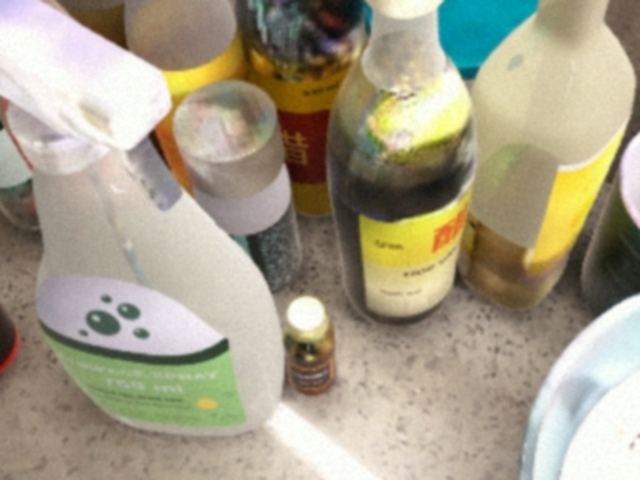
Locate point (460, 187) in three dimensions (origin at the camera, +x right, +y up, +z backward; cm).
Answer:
(6.2, 2.3, -38.8)

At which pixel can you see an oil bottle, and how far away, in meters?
(527, 194), 0.394 meters

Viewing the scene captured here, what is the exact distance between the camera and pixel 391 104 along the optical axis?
348mm

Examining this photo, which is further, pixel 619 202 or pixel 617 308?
pixel 619 202

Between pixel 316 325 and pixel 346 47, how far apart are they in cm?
13.5

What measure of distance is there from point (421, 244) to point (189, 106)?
0.418 ft

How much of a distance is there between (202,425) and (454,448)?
0.131 meters

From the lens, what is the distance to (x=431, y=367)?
19.10 inches

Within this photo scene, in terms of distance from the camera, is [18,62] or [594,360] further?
[594,360]

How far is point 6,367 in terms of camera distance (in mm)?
502

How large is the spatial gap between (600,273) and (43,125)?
30.3 cm

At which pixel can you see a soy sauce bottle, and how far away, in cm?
[412,162], 36.2 cm

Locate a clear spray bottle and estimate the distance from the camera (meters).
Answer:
[148,344], 0.372 meters

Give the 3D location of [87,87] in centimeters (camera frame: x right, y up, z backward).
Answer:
(-6.3, 4.1, -23.7)

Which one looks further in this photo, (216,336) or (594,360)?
(594,360)

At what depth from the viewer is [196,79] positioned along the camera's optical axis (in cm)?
42.0

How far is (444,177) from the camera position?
374mm

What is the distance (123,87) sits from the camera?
0.237 meters

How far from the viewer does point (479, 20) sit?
1.389 ft

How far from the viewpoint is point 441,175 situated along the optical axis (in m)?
0.372
